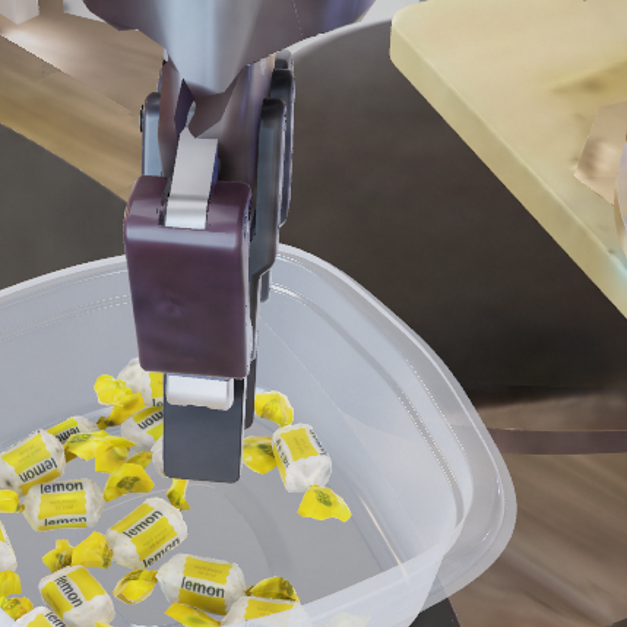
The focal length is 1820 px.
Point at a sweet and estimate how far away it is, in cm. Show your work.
Location: (221, 578)
Opposite edges: (125, 575), (299, 597)
Span in the image = √((299 - 125)² + (597 - 575)²) = 175 px
Actual span ≈ 5.3 cm
Distance from the camera = focal length · actual span / span in the image = 1820 · 5.3 / 175 = 55.1 cm
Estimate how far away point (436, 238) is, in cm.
112.5
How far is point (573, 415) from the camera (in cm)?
104.3
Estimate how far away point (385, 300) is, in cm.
108.2
